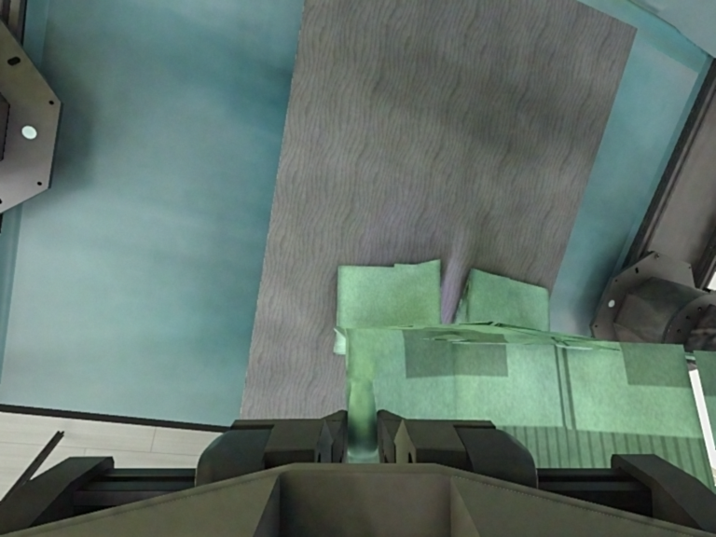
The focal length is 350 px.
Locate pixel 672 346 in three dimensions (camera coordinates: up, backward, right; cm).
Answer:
(-5.1, -23.2, 20.6)

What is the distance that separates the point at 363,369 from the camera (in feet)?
0.588

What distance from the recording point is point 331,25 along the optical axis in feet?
1.050

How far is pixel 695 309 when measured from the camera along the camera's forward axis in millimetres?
503

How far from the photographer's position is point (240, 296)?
1.501ft

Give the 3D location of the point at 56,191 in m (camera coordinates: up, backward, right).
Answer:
(0.083, -0.382, -0.325)

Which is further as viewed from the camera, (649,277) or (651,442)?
(649,277)

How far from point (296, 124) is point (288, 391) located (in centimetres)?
28.1

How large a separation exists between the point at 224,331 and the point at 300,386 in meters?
0.137

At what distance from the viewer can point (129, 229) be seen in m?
0.408

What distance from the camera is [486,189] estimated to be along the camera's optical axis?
1.304 feet

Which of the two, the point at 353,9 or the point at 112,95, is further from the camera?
the point at 112,95

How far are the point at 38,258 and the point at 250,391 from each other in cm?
27.7

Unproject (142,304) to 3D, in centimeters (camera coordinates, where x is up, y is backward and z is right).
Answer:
(-4.4, -43.1, -26.2)

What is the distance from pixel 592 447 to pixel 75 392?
1.770ft

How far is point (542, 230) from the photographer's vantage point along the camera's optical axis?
1.408 feet

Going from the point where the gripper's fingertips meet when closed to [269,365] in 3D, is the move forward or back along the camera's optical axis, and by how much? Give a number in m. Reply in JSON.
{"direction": "forward", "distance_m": 0.221}

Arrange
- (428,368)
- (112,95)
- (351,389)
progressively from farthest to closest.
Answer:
1. (112,95)
2. (428,368)
3. (351,389)

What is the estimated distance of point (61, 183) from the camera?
381mm

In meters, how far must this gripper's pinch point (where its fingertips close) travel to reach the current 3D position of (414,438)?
0.089

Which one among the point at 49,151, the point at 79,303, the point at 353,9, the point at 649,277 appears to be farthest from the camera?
the point at 649,277

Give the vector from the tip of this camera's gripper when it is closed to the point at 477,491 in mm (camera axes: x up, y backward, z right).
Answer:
(38, 109, 17)

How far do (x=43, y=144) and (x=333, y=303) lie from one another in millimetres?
321

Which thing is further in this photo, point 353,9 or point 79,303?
point 79,303

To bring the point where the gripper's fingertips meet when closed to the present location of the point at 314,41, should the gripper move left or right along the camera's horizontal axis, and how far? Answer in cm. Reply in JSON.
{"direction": "left", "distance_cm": 4.1}

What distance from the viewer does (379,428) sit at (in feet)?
0.484

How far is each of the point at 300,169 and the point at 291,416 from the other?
0.274 metres
